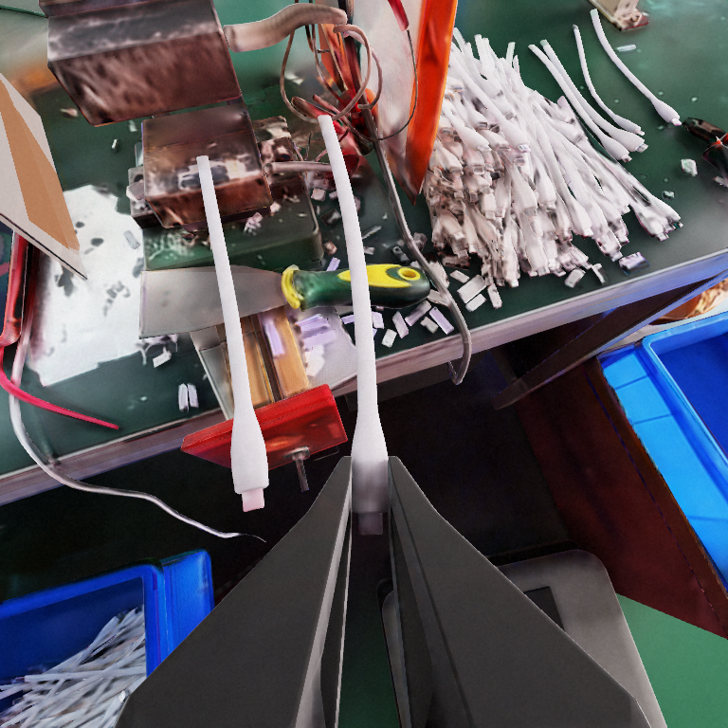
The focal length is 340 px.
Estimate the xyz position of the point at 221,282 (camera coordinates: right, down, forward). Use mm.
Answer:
(-68, -39, 162)

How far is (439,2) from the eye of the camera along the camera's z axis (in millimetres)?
176

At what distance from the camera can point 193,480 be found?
36.80 inches

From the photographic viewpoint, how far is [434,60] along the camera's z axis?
7.86 inches

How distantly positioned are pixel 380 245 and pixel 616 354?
2.004ft

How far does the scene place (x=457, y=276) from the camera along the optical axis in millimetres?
275

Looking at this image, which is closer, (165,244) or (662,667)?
(165,244)

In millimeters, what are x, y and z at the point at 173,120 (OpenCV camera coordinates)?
(-128, -164, 228)

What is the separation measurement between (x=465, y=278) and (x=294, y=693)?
0.275 m

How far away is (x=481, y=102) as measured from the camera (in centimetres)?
28.4

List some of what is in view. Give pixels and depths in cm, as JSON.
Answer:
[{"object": "green yellow putty knife", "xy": [183, 288], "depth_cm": 22.0}, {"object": "black pliers", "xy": [714, 150], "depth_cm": 30.9}, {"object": "white cable", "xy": [364, 501], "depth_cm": 10.4}]

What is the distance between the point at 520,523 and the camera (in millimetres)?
887

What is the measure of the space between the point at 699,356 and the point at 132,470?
1.363 m

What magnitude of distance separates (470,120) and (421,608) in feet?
1.053

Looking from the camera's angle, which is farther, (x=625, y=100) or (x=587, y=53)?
(x=587, y=53)

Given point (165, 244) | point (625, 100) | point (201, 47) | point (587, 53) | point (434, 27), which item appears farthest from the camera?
point (587, 53)

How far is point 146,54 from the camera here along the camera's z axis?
0.141 metres

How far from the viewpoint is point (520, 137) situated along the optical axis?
24.4 cm
